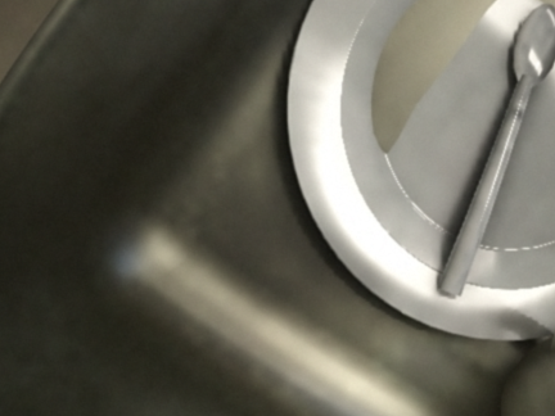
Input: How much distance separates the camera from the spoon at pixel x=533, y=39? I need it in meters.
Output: 0.305
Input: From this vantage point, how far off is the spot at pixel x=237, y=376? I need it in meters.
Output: 0.306
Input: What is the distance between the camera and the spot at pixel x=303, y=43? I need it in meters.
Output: 0.300
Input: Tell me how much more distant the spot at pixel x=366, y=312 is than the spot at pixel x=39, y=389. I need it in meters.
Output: 0.130
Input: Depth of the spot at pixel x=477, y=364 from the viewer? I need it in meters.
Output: 0.327
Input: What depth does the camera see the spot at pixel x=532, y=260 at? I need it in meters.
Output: 0.320
